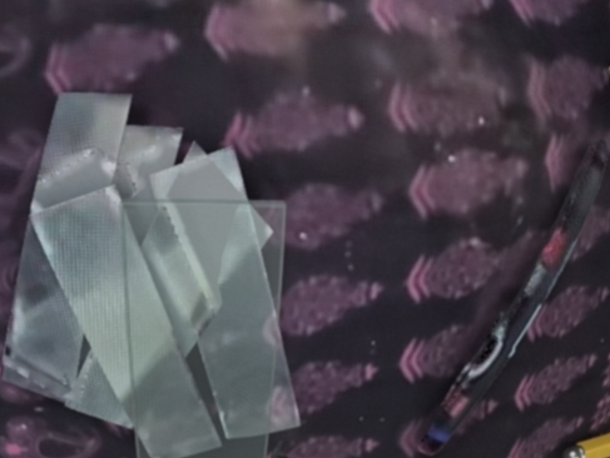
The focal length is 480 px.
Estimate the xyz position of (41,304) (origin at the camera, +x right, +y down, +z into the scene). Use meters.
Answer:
(-0.084, 0.025, 0.138)

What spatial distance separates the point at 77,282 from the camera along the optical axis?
0.132 meters

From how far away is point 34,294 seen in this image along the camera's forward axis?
137mm

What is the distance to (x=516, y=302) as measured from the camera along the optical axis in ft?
0.560

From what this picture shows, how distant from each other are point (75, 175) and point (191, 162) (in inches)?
1.39

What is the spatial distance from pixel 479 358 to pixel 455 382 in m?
0.013

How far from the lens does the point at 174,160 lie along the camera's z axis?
5.56 inches

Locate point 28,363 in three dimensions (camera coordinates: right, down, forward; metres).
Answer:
(-0.093, 0.046, 0.141)

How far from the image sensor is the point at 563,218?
165mm

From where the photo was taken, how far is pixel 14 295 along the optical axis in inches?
5.34

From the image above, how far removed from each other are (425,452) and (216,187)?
132 millimetres

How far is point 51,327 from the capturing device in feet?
0.459

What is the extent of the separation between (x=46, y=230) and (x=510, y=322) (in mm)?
162

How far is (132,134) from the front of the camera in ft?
0.446
